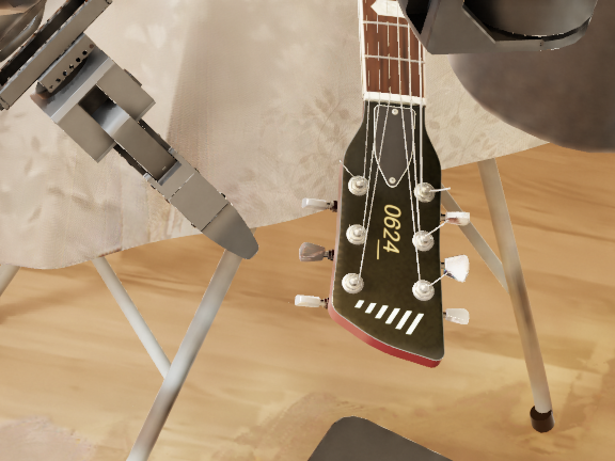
As for the wine red guitar at pixel (399,305) and point (511,402), the farther away is point (511,402).
From where the picture was taken, point (580,350) is about 2.9 m away.
The depth at point (283,410) is 2.8 m.
In the real scene, the wine red guitar at pixel (399,305) and point (249,321) are separated by 1.1 m, point to point.
The real-world distance between point (456,160) and point (580,350) is approximately 0.6 m.
Point (456,160) is at a depth of 2.4 m.
The distance between the lens and point (249,321) is 2.9 m.
The camera's distance to point (608,318) comes out to 3.0 m.
